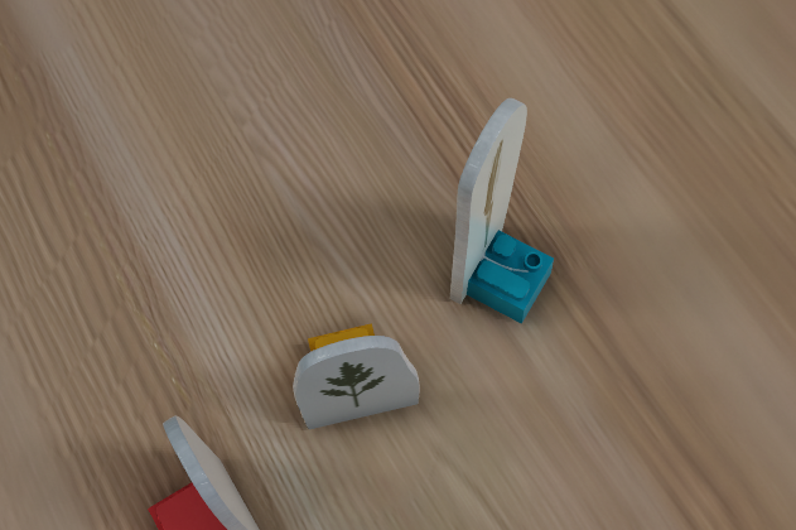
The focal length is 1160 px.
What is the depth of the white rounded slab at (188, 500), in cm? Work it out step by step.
True size ≈ 3.8 cm
Endpoints: (153, 520), (229, 478)
Apparent size = sqrt((229 - 153)^2 + (520 - 478)^2) = 87 px
Distance = focal length * true size / apparent size = 1160 * 3.8 / 87 = 50.7 cm
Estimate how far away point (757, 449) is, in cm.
55.0
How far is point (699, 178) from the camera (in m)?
0.612
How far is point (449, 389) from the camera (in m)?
0.567
